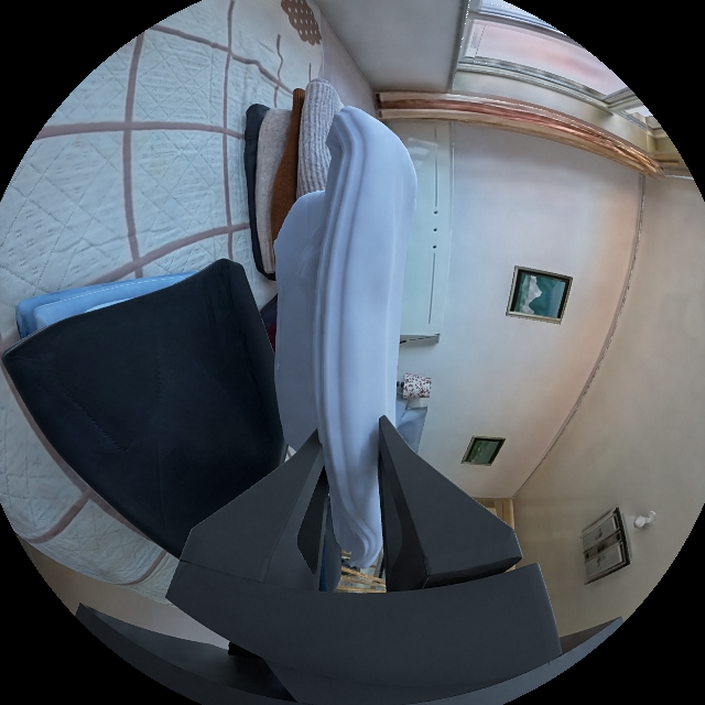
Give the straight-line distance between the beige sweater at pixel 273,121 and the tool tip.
17.4in
